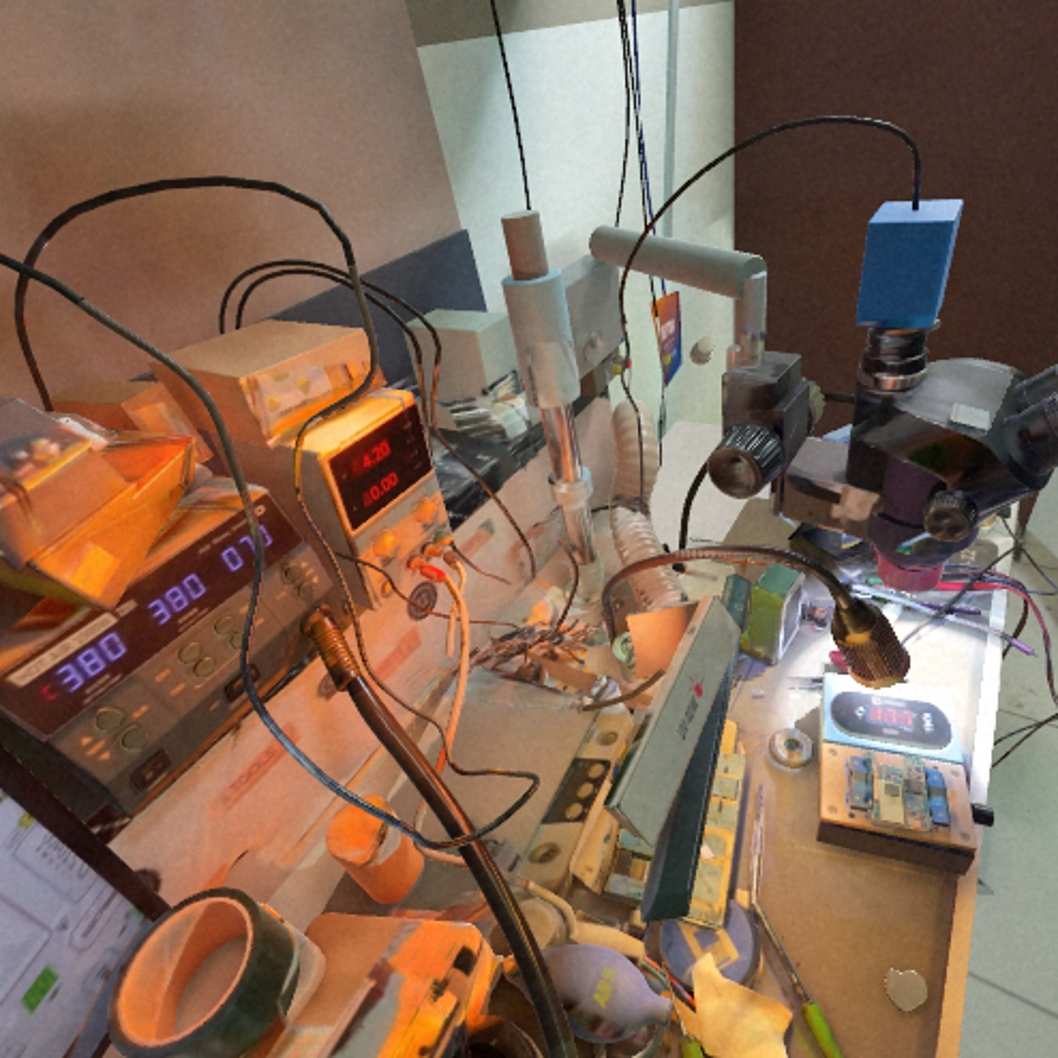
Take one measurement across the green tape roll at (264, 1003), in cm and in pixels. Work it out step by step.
Physical span ≈ 11.4 cm
Edges: (140, 938), (268, 1040)
Span in the image = √((268 - 140)² + (1040 - 938)²) = 164 px
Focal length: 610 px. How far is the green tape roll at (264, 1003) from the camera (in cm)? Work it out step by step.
Depth = focal length · physical span / span in the image = 610 · 11.4 / 164 = 42.4 cm
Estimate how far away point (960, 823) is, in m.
0.48
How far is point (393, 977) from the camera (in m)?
0.45
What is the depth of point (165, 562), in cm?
40.0
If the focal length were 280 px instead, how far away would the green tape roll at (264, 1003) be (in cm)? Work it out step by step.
Depth = focal length · physical span / span in the image = 280 · 11.4 / 164 = 19.5 cm
